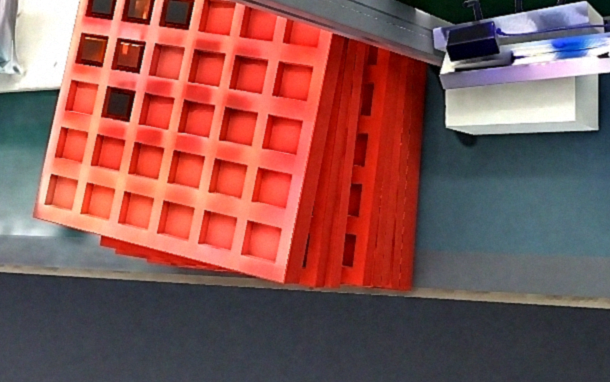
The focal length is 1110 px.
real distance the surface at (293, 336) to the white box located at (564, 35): 1.31 meters
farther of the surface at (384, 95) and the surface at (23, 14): the surface at (23, 14)
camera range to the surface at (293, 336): 2.59 meters
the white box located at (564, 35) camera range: 1.46 meters
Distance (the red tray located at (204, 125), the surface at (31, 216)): 0.64 meters
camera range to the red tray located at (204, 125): 1.51 meters
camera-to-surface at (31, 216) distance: 2.02 meters
